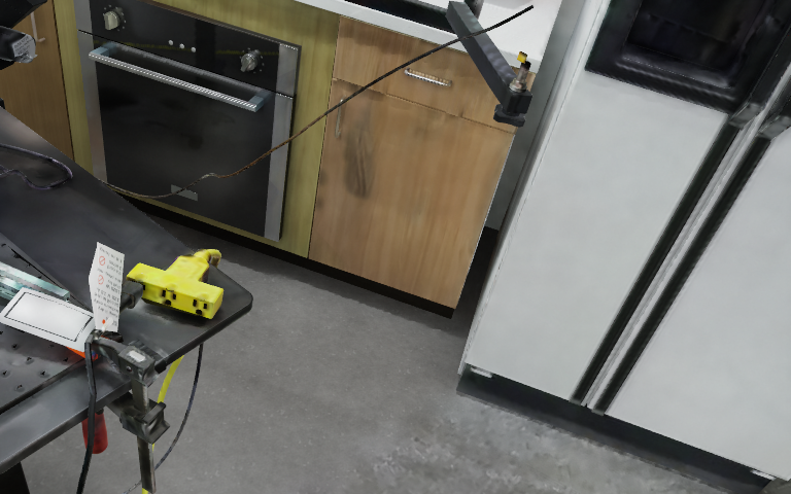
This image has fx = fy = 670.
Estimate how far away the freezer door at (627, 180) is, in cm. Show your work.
Physical size ≈ 32.3 cm
Edge pixels: (545, 149), (700, 209)
Size in pixels = sqrt((700 - 545)^2 + (209 - 149)^2) = 166 px
Distance from the camera = focal length * physical size / size in pixels = 670 * 32.3 / 166 = 130.4 cm
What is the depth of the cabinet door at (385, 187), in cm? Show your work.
Physical size ≈ 44.8 cm
Edge pixels: (320, 166), (484, 221)
Size in pixels = sqrt((484 - 320)^2 + (221 - 166)^2) = 173 px
Distance from the camera = focal length * physical size / size in pixels = 670 * 44.8 / 173 = 173.5 cm
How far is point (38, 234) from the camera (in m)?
0.85
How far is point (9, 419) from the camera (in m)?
0.65
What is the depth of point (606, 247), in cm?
141.0
